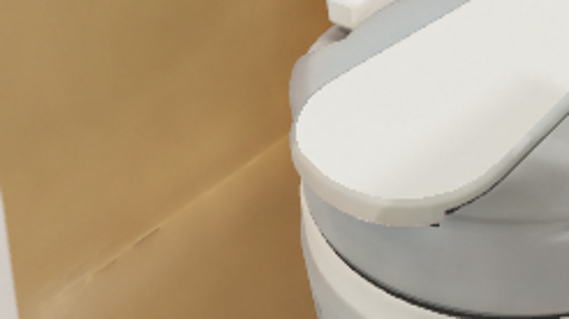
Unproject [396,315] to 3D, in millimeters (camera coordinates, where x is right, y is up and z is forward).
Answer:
(20, -27, 152)

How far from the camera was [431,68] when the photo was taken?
0.15m

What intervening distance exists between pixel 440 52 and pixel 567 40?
0.89 inches

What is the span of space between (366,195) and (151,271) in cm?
14.9

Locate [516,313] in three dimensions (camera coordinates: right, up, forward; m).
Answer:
(0.038, -0.025, 0.142)

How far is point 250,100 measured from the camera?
0.26 m

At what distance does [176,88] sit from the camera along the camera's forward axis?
0.749 feet

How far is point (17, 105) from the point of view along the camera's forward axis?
0.20 m

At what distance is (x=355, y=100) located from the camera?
0.15m

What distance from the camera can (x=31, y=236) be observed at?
217 millimetres

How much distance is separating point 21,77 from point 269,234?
13.2cm

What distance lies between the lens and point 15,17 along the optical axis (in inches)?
7.28

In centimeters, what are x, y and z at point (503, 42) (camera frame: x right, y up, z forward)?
(4.0, 2.1, 15.6)

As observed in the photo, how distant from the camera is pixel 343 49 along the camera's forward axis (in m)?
0.17

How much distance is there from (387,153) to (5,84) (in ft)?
0.32

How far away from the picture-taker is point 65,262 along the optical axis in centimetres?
23.3
